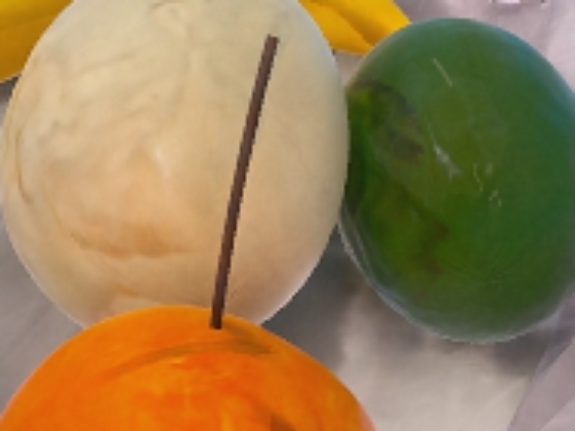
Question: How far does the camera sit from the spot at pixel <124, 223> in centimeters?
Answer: 12 centimeters.

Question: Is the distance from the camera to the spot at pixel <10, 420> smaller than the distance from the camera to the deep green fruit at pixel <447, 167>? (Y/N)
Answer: Y.

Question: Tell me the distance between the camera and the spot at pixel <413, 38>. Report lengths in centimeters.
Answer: 16 centimeters.

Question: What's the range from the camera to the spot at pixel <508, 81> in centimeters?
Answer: 14 centimeters.

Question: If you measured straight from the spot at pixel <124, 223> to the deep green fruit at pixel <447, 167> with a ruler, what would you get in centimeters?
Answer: 5 centimeters.

